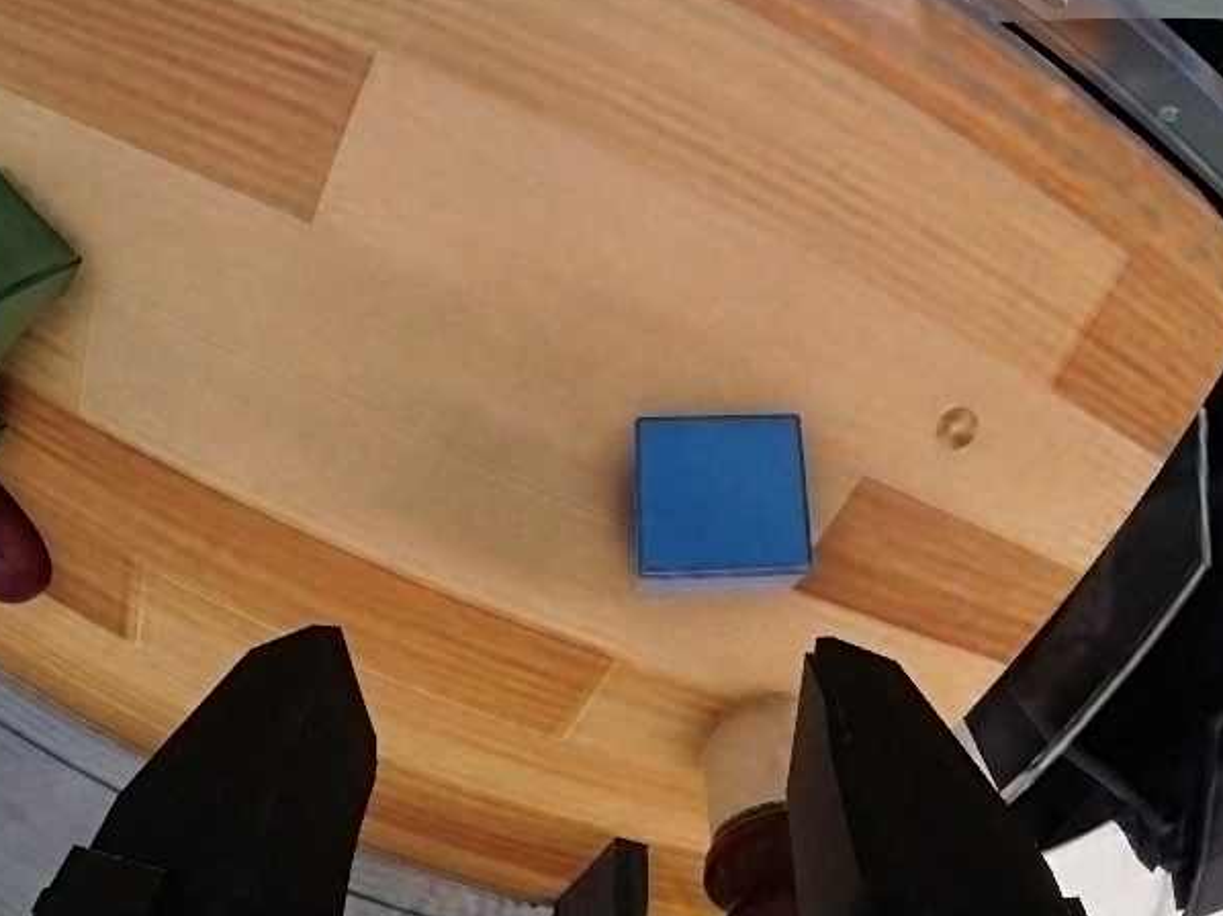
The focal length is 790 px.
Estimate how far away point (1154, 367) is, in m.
0.134
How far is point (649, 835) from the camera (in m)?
0.185
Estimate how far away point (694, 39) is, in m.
0.113
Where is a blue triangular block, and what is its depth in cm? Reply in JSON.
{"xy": [698, 536], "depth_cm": 12.8}
